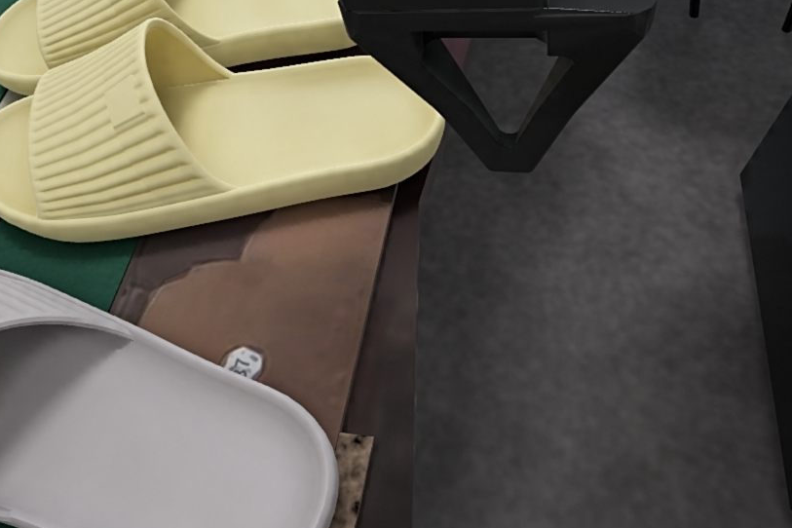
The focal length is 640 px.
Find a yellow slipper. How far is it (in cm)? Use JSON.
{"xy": [217, 147], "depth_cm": 35.5}
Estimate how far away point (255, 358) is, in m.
0.31
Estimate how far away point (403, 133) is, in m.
0.36
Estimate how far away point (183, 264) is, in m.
0.34
